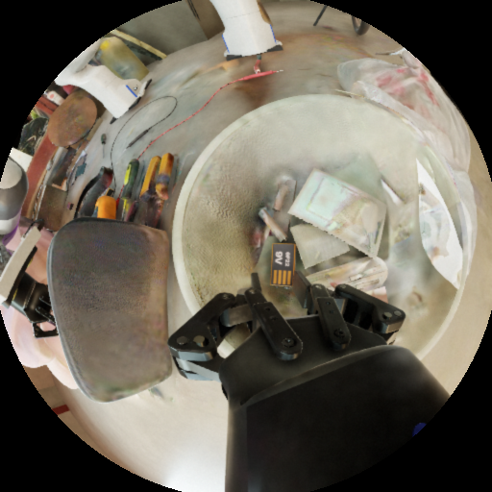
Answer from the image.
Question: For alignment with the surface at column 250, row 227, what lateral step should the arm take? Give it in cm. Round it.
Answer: Left: 2cm.

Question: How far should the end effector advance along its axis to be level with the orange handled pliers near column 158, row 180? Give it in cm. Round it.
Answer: 11cm.

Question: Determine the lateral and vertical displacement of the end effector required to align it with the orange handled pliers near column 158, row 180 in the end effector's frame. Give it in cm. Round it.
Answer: Left: 17cm; up: 12cm.

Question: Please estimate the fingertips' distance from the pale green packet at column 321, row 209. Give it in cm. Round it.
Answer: 8cm.

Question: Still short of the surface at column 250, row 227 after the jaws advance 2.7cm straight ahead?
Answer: Yes.

